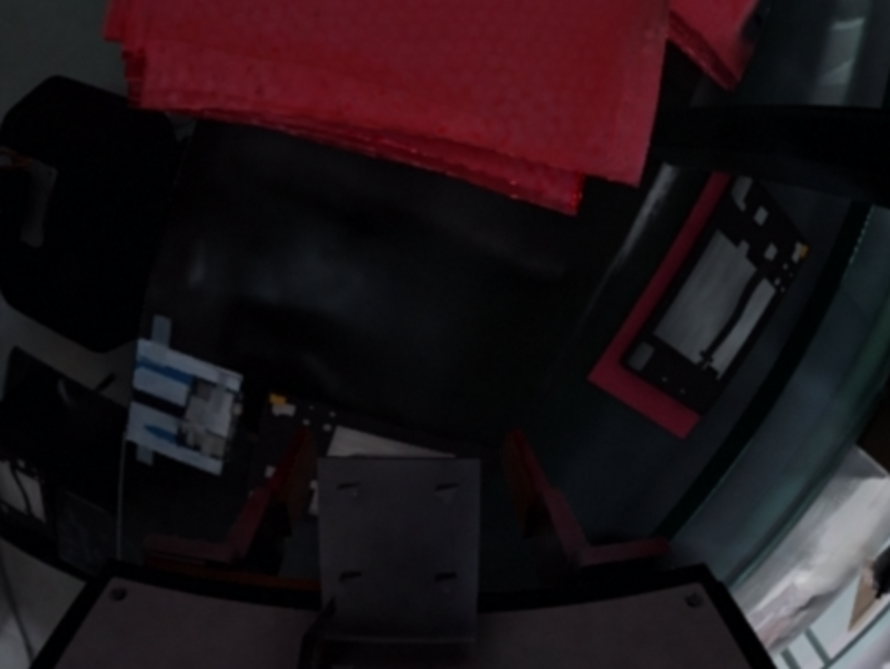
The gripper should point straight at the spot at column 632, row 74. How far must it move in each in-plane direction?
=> 12.7cm right and 17.4cm up.
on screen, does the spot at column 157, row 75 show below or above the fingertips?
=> The spot at column 157, row 75 appears above the fingertips in the picture.
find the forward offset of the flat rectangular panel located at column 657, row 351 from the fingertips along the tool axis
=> Close to 24.9cm.
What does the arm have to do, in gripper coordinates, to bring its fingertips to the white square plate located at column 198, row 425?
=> The hand-frame displacement from the fingertips to the white square plate located at column 198, row 425 is 21.9cm left, 11.9cm down and 22.5cm forward.
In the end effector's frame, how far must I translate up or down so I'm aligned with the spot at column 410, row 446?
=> The TCP, moving up or down in the tool frame to center on the spot at column 410, row 446, needs to go 14.6cm down.
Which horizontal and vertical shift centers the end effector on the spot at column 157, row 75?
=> About 13.6cm left and 17.1cm up.
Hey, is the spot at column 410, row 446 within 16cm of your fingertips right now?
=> no
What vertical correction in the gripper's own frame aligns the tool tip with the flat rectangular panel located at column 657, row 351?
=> The up/down offset of the flat rectangular panel located at column 657, row 351 from the tool axis, in the gripper's frame, is 4.9cm down.
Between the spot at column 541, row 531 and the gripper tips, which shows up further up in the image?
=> In the image, the gripper tips appear further up.
